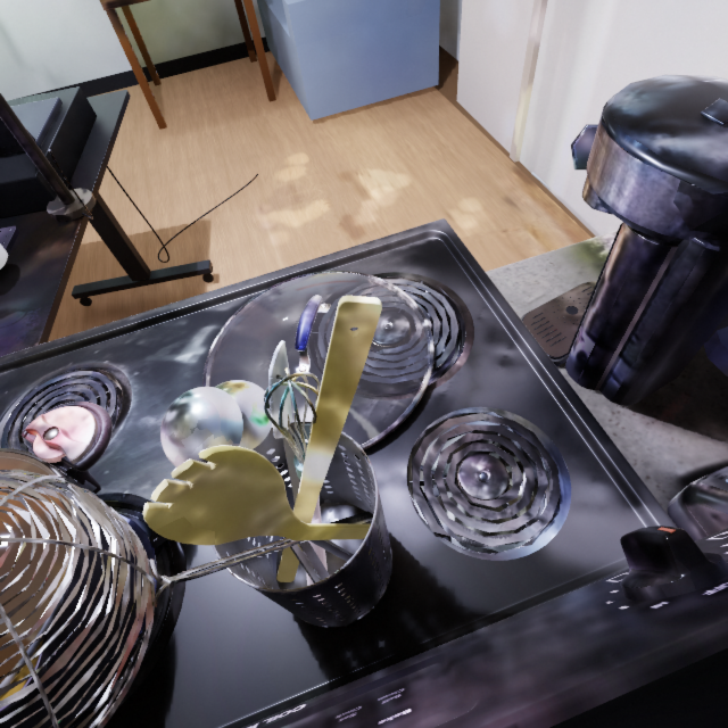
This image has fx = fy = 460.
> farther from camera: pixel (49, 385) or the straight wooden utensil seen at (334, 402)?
pixel (49, 385)
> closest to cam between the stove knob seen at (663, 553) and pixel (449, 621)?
the stove knob seen at (663, 553)
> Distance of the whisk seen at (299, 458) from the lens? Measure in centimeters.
37.0 centimeters
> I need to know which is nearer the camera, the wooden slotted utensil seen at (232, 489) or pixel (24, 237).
the wooden slotted utensil seen at (232, 489)
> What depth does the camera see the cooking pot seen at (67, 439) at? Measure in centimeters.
40.0 centimeters
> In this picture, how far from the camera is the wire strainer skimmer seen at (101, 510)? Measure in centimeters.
25.0 centimeters
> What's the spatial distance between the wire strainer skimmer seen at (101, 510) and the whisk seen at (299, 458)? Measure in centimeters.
15.0 centimeters
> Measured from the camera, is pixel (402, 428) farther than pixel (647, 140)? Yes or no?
yes
